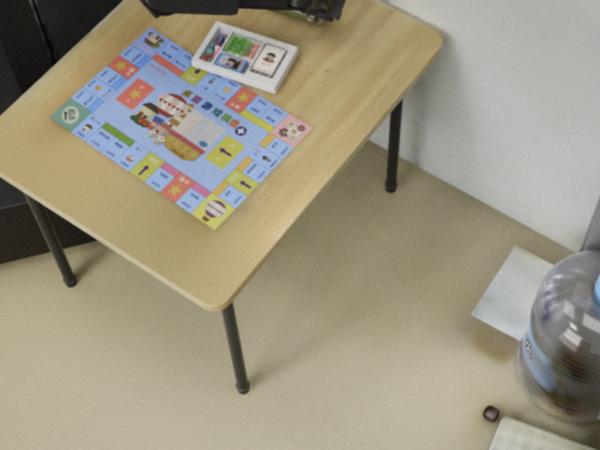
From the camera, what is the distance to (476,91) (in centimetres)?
223.2

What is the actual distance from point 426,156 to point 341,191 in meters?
0.217

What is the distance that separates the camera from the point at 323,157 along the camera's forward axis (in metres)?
1.989

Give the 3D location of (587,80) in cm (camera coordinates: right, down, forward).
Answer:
(54.1, -27.2, 200.3)

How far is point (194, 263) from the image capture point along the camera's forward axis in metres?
1.880

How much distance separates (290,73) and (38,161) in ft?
1.664

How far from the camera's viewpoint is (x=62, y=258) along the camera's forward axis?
234.4cm

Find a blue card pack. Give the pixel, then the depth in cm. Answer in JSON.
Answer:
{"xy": [232, 65], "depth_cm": 208.6}

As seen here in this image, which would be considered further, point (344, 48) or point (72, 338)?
point (72, 338)

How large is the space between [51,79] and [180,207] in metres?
0.403

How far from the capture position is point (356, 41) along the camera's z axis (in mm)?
2133

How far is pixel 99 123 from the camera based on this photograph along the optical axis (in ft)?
6.703

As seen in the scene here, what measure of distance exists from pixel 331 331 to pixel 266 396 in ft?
0.680

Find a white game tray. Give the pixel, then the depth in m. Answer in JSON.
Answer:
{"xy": [201, 64], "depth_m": 2.092}

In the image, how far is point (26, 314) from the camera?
2.417 meters

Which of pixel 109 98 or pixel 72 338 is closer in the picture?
pixel 109 98

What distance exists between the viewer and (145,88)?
6.836 feet

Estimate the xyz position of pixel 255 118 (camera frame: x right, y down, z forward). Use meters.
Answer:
(-0.084, -0.203, 2.038)

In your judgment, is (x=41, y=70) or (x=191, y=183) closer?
(x=191, y=183)

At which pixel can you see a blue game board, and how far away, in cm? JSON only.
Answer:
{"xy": [184, 131], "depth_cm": 202.7}
